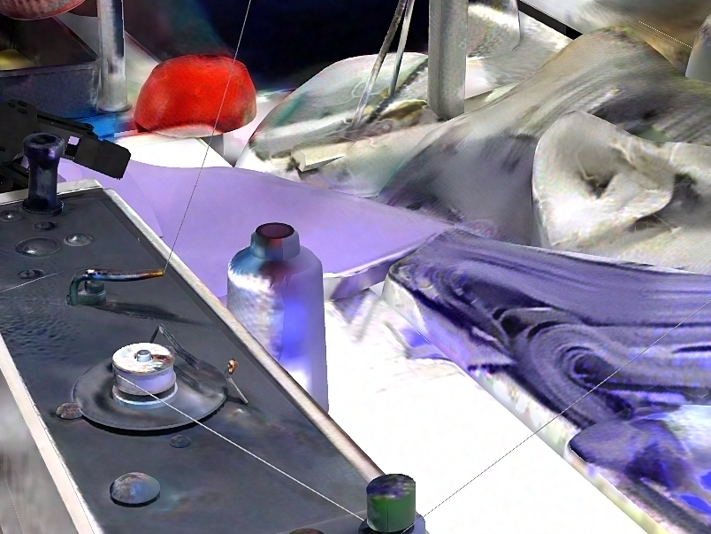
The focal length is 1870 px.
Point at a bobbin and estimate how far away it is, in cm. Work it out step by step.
Position in the image: (144, 376)
Opposite edges: (114, 368), (173, 368)
Size in pixels = 173 − 114 = 59 px
True size ≈ 2.1 cm
Distance = focal length × true size / size in pixels = 1870 × 2.1 / 59 = 66.6 cm
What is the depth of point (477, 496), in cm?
101.8
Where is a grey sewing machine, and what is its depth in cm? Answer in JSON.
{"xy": [38, 344], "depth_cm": 70.9}
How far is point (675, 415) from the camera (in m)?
1.090
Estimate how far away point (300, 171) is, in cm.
149.6
